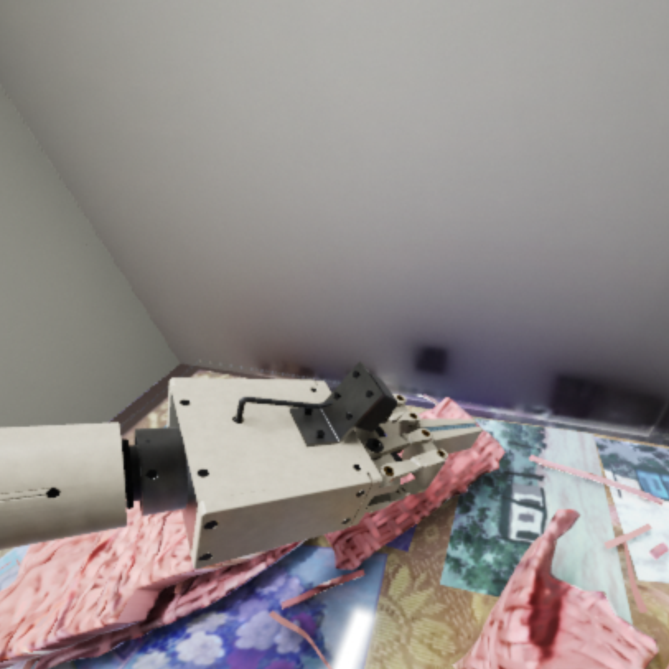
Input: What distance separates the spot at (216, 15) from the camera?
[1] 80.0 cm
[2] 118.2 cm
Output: 2
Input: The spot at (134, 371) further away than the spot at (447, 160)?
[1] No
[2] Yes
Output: 2
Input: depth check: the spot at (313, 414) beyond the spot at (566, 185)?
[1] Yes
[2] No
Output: 2
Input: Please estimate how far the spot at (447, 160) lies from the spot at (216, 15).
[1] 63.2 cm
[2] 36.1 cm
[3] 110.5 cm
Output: 1
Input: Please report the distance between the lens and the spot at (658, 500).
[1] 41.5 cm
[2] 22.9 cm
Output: 2
